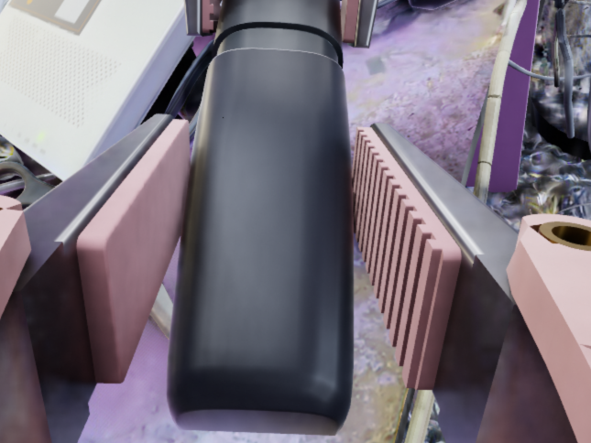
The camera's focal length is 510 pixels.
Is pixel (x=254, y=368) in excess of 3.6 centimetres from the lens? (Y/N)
Y.
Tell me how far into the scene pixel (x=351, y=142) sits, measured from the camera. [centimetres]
Around 29.4 centimetres.
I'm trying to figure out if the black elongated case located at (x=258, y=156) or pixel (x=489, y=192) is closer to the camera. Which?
The black elongated case located at (x=258, y=156).
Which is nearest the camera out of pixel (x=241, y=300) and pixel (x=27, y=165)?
Pixel (x=241, y=300).
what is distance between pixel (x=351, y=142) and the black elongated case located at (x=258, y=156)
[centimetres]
Around 20.1 centimetres.
